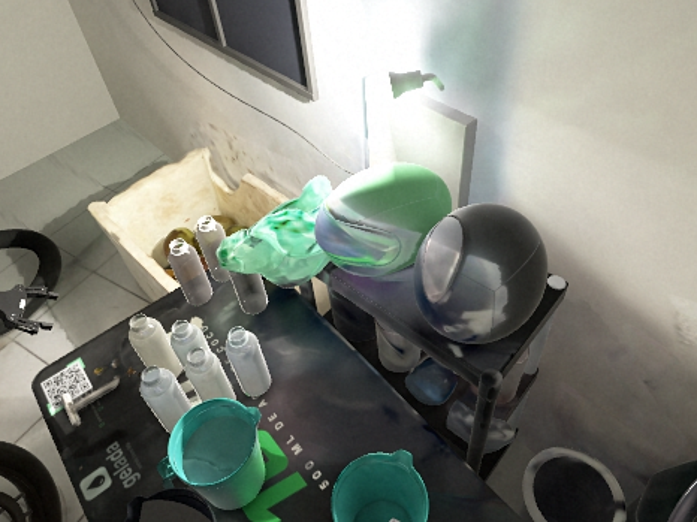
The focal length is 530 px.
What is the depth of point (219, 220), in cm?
227.9
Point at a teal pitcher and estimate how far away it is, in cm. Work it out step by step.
Pixel: (204, 462)
Edges: (171, 433), (264, 467)
Apparent size = sqrt((264 - 171)^2 + (467 - 433)^2) = 99 px
Physical size: about 18.5 cm
Depth = focal length * physical size / apparent size = 530 * 18.5 / 99 = 99.0 cm
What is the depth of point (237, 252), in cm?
118.9
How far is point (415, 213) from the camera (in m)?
1.051
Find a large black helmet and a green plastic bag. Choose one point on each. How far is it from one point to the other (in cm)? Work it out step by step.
Large black helmet: pixel (462, 255), depth: about 92.5 cm
Green plastic bag: pixel (286, 234), depth: about 116.1 cm
Offset in the image plane: about 34.1 cm
Depth offset = 116.1 - 92.5 = 23.6 cm
Distance = sqrt(offset in the image plane^2 + depth offset^2) = sqrt(34.1^2 + 23.6^2) = 41.5 cm
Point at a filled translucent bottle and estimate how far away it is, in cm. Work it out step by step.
Pixel: (207, 386)
Edges: (192, 385), (224, 369)
Apparent size = sqrt((224 - 192)^2 + (385 - 369)^2) = 36 px
Physical size: about 6.7 cm
Depth = focal length * physical size / apparent size = 530 * 6.7 / 36 = 98.6 cm
